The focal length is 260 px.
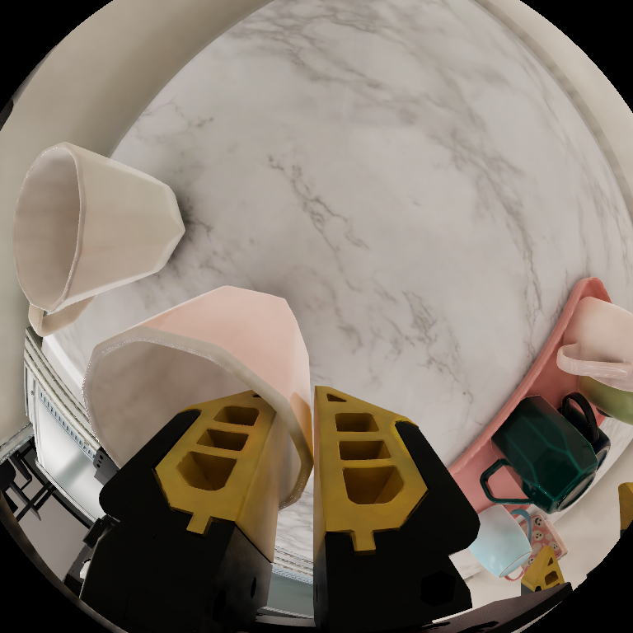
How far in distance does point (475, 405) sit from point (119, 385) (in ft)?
0.89

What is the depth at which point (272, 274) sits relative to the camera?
0.603 feet

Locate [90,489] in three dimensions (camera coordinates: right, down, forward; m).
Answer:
(-0.472, 0.360, 0.304)

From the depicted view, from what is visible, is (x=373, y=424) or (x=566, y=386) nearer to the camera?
(x=373, y=424)

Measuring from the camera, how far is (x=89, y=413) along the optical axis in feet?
0.20

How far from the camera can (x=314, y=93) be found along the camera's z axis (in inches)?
5.73

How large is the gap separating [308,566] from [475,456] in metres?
0.36

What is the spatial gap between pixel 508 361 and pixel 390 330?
12.8cm

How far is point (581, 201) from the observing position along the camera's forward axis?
0.487 feet

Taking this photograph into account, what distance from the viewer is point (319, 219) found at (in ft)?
0.57

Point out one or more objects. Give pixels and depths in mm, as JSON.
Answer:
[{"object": "light blue mug", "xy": [502, 529], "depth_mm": 202}, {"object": "white mug", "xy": [73, 235], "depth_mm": 118}, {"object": "dark green mug", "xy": [537, 465], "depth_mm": 139}]

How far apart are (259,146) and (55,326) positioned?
193 mm

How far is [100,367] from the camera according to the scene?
0.201 feet

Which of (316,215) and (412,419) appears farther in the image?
(412,419)

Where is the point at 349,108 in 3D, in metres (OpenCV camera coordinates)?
(0.024, -0.155, 0.148)

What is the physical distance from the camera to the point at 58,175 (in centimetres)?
8.0

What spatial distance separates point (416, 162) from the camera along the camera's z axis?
15.8 centimetres
